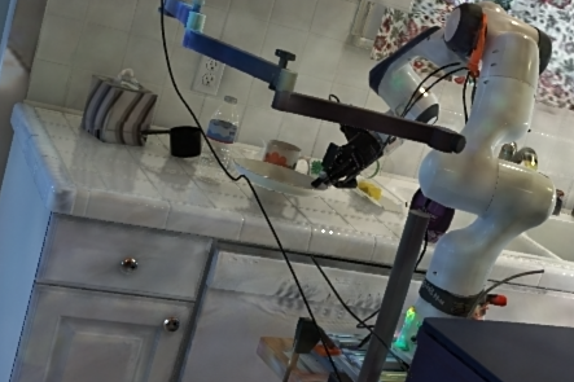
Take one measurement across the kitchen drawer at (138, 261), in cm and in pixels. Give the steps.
Real size ≈ 32.3 cm
Edge pixels: (42, 246), (203, 271)
Size in pixels = √((203 − 42)² + (271 − 246)²) = 163 px
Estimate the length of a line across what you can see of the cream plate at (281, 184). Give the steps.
Real size ≈ 20.2 cm
Edge pixels: (233, 164), (322, 193)
Size in pixels = √((322 − 233)² + (193 − 164)²) = 94 px
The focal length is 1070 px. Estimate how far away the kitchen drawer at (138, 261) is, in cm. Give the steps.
Depth = focal length × real size ÷ size in pixels = 1070 × 32.3 ÷ 163 = 212.0 cm
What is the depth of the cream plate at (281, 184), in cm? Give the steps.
Depth = focal length × real size ÷ size in pixels = 1070 × 20.2 ÷ 94 = 229.9 cm
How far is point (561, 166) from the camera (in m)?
3.304
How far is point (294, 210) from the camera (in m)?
2.381
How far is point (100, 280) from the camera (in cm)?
211.9
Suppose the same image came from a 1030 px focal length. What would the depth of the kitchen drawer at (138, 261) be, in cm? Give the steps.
Depth = focal length × real size ÷ size in pixels = 1030 × 32.3 ÷ 163 = 204.1 cm
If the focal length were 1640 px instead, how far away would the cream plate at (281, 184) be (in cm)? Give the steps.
Depth = focal length × real size ÷ size in pixels = 1640 × 20.2 ÷ 94 = 352.4 cm
